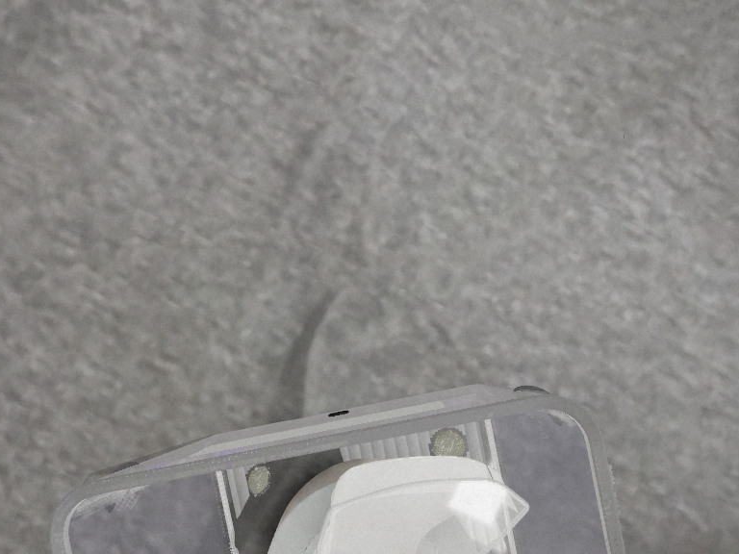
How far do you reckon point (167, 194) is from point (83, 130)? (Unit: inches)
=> 1.2 inches.
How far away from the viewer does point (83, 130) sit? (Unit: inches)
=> 8.5 inches.
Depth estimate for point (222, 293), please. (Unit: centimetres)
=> 21.6 centimetres.
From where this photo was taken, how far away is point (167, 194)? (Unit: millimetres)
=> 215 millimetres.
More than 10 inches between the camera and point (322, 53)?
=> No.
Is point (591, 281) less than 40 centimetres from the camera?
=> Yes.
